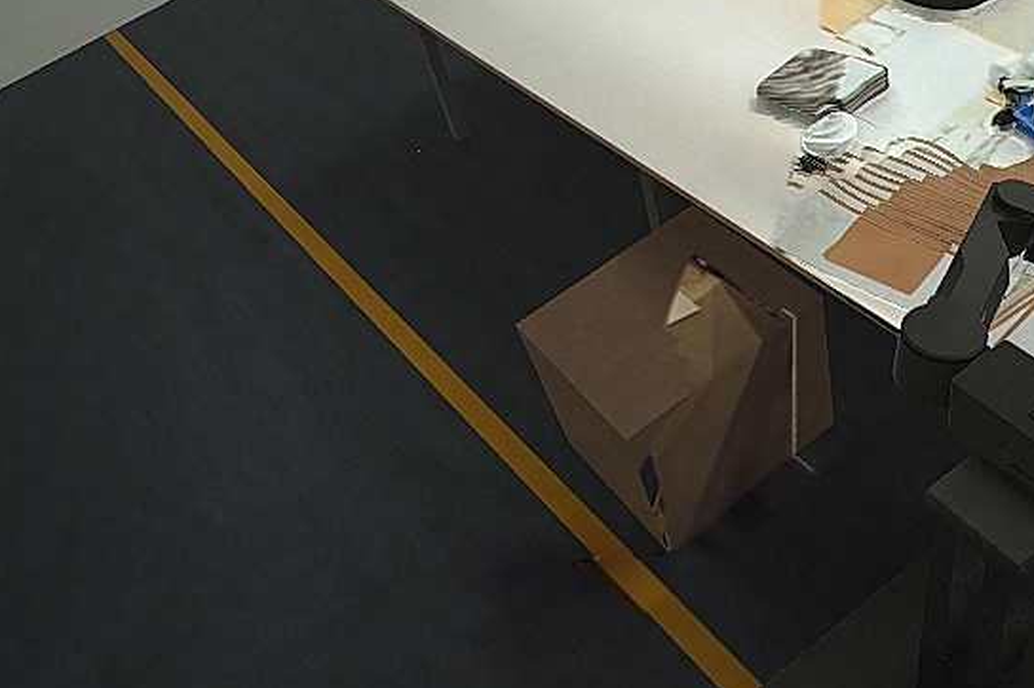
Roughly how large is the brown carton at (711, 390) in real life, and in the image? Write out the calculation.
Physical size ~ 71.3 cm
Edge pixels: (610, 260), (773, 469)
Size in the image = sqrt((773 - 610)**2 + (469 - 260)**2) = 265 px
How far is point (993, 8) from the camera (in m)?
2.704
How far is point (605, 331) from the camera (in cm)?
246.4
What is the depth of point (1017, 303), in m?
2.002
